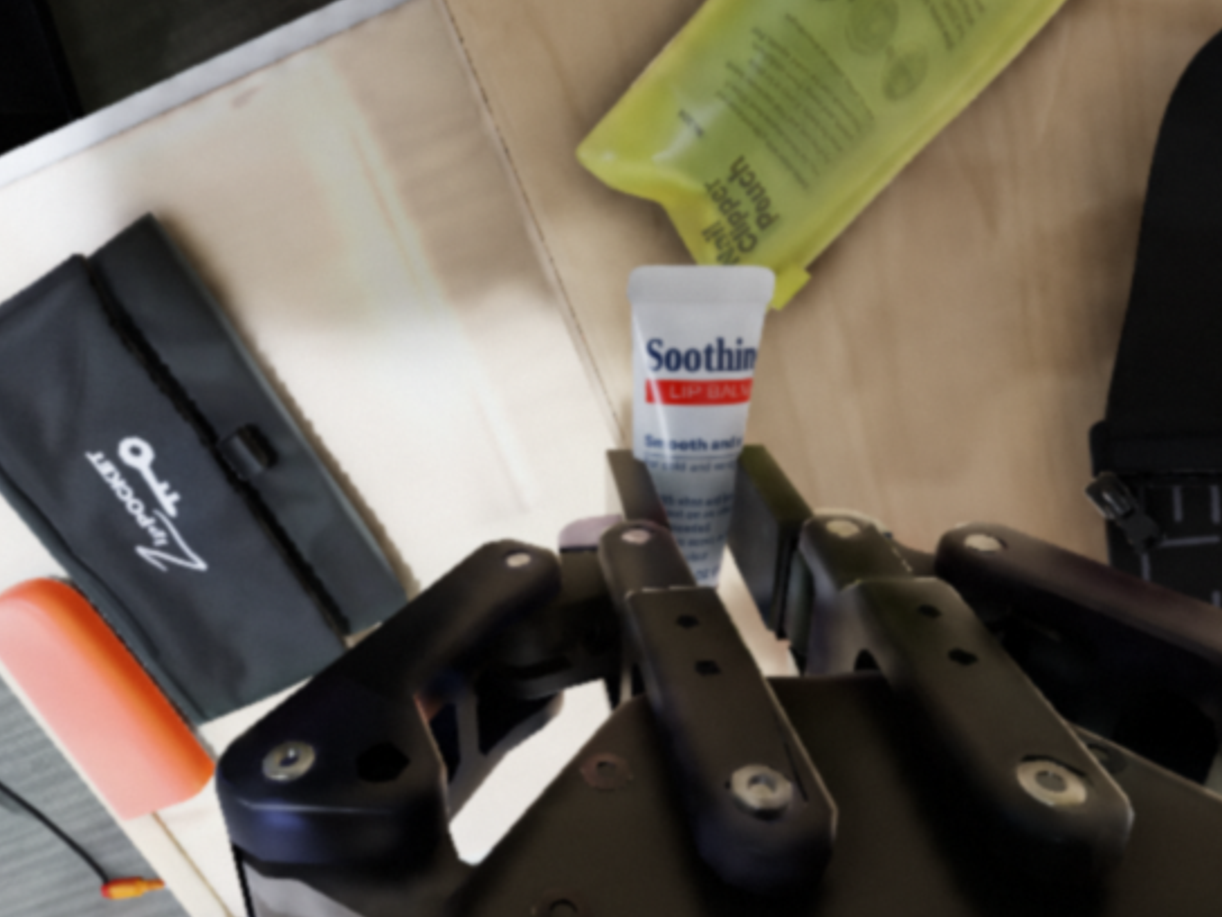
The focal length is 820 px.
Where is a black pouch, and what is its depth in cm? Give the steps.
Position in the image: (176, 536)
Endpoints: (56, 561), (280, 401)
Span in the image = √((280 − 56)² + (561 − 401)²) = 275 px
Real span ≈ 10.3 cm
Depth = focal length × real span / span in the image = 820 × 10.3 / 275 = 30.7 cm
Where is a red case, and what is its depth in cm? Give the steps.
Position in the image: (124, 751)
Endpoints: (11, 586), (177, 804)
Span in the image = √((177 − 11)² + (804 − 586)²) = 274 px
Real span ≈ 11.5 cm
Depth = focal length × real span / span in the image = 820 × 11.5 / 274 = 34.4 cm
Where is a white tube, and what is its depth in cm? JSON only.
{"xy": [681, 351], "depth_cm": 15.3}
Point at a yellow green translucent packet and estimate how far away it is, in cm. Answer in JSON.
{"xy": [800, 126], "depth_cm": 17.1}
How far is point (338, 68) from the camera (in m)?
0.253
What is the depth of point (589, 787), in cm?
8.2
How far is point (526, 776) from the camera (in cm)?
36.8
